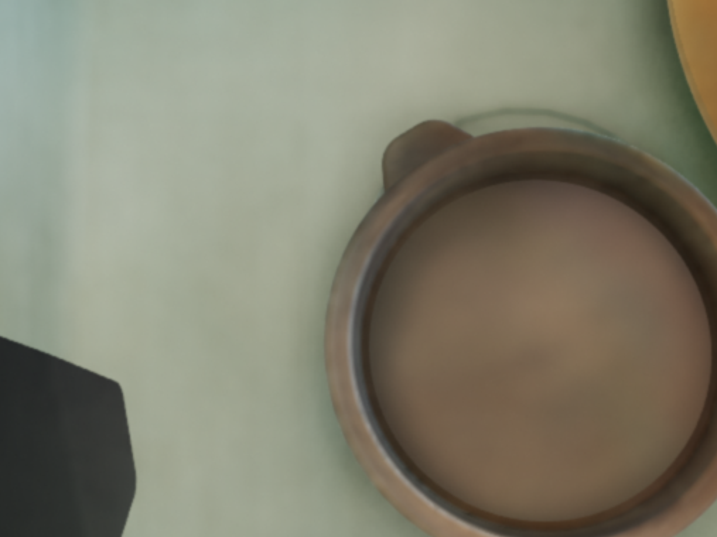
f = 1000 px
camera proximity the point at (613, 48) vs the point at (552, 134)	The point at (552, 134).
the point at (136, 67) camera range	19 cm.
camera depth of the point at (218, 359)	18 cm.
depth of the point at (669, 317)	15 cm.
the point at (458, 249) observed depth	16 cm.
